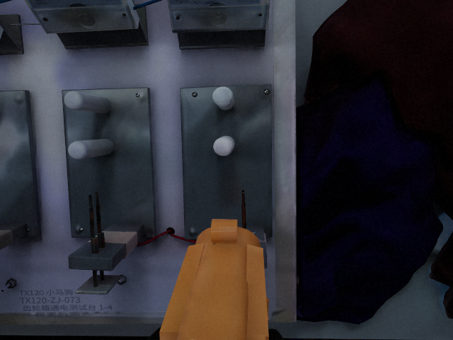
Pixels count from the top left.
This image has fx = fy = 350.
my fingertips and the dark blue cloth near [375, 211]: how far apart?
approximately 264 mm
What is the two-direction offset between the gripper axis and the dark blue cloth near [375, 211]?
right 133 mm, down 55 mm
